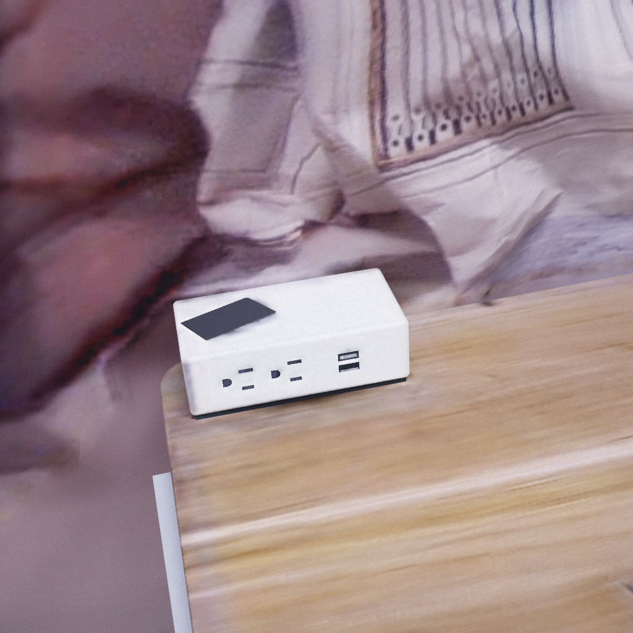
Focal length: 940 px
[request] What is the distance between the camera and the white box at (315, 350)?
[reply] 57.8 cm
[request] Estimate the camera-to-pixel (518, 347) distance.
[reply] 63.0 cm
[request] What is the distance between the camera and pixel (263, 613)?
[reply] 46.3 cm
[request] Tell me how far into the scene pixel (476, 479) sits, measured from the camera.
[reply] 53.0 cm
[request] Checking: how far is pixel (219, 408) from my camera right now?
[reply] 58.6 cm
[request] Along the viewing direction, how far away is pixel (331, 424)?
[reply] 57.7 cm
